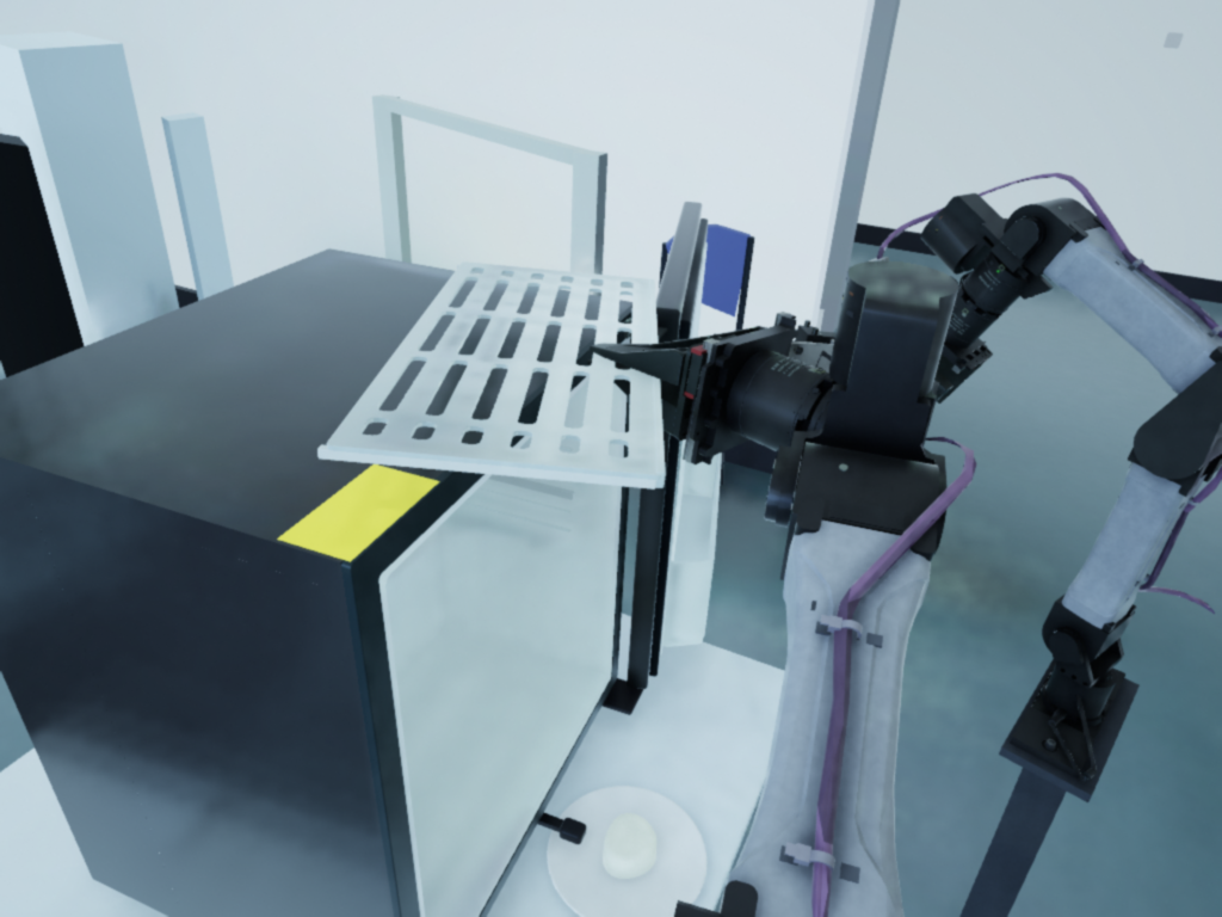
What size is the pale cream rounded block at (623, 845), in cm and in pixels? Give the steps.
Actual size ≈ 5.1 cm
Edges: (603, 845), (656, 845)
Apparent size = 656 − 603 = 53 px
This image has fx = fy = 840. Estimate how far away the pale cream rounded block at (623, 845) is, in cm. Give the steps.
Distance = focal length × actual size ÷ apparent size = 840 × 5.1 ÷ 53 = 80.8 cm
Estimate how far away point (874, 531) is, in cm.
39.2
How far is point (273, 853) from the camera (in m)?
0.607
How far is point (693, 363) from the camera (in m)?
0.508
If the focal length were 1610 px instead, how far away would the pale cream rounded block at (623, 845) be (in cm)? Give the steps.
Distance = focal length × actual size ÷ apparent size = 1610 × 5.1 ÷ 53 = 154.9 cm
